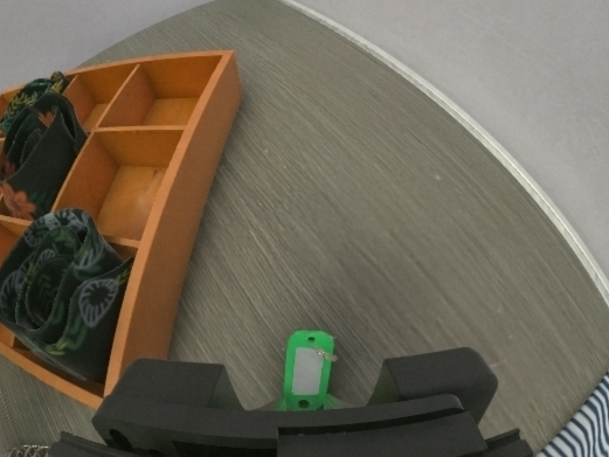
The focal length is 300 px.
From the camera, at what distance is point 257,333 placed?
0.17 meters

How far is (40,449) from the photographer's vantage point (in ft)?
0.38

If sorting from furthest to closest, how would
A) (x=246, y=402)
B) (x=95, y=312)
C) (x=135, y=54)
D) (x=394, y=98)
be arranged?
1. (x=135, y=54)
2. (x=394, y=98)
3. (x=246, y=402)
4. (x=95, y=312)

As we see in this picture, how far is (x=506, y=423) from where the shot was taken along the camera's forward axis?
0.461 ft

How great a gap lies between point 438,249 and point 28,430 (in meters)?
0.34

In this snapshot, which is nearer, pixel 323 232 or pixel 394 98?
pixel 323 232

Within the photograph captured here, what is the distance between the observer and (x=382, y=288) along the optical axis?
183 mm

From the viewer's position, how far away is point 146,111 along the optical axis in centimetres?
24.0

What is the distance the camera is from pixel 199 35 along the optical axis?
0.31m

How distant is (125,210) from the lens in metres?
0.20

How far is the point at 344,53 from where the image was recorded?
11.43 inches

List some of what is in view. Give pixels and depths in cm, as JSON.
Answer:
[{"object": "green plastic key tag", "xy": [303, 376], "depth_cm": 13.8}]

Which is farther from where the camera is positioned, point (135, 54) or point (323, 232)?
point (135, 54)

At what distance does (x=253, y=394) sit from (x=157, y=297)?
0.254 feet

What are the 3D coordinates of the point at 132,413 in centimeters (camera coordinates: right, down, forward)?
(-2.6, 2.8, 3.5)

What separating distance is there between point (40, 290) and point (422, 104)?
33.0 cm

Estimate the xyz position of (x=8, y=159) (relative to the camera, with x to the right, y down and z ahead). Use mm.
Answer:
(-227, -54, 150)

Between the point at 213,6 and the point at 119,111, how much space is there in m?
0.29
